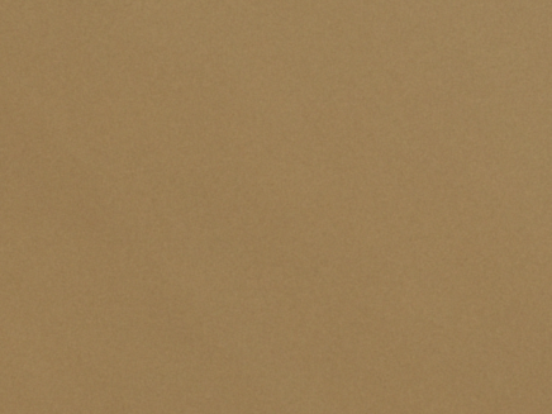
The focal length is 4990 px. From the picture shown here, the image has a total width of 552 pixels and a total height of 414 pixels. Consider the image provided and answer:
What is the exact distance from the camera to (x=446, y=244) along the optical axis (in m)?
0.86

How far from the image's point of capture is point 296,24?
0.84 metres

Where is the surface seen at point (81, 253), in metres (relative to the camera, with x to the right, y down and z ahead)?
(-0.034, 0.008, 0.886)

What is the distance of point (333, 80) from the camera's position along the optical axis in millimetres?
848

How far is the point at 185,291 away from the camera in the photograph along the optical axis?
88.4 centimetres

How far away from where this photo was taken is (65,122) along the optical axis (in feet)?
2.85

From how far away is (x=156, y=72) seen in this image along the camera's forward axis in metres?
0.86

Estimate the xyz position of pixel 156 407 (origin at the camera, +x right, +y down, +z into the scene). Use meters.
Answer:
(-0.022, 0.036, 0.901)

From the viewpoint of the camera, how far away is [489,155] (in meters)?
0.85

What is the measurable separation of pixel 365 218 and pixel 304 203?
0.036ft

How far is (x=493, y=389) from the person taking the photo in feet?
2.87

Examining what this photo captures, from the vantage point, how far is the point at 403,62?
2.762 feet

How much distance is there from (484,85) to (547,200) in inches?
0.96

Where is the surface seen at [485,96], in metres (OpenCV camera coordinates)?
(0.035, -0.019, 0.841)

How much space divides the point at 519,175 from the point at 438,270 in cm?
2.7
